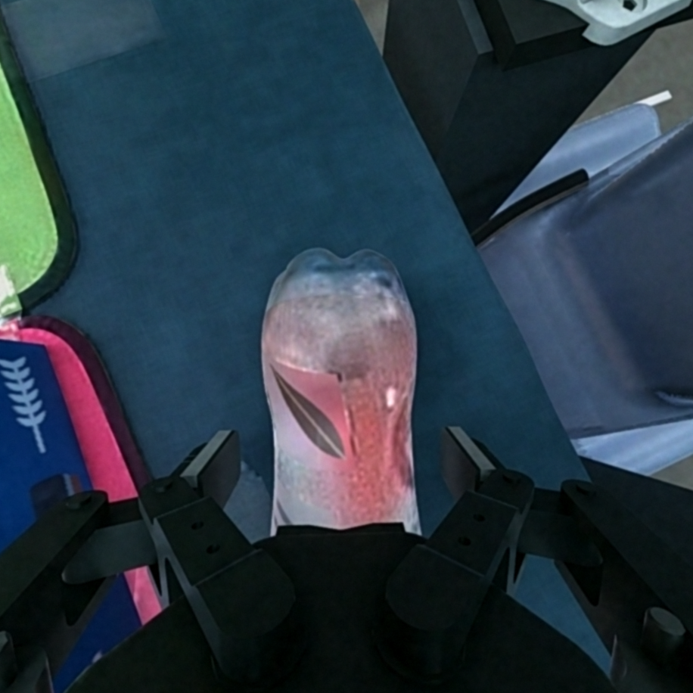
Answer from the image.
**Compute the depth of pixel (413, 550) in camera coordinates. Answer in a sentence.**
From where the picture was taken, pixel (413, 550) is about 6.2cm away.

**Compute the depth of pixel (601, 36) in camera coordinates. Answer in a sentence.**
From where the picture was taken, pixel (601, 36) is about 18.9cm away.

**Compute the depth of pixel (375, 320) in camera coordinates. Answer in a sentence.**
From where the picture was taken, pixel (375, 320) is about 11.8cm away.

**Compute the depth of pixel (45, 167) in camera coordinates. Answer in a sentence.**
From where the picture was taken, pixel (45, 167) is about 18.8cm away.

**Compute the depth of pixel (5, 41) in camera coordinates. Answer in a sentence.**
From where the picture was taken, pixel (5, 41) is about 19.7cm away.

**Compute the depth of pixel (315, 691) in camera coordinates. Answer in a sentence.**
From where the picture was taken, pixel (315, 691) is about 4.8cm away.

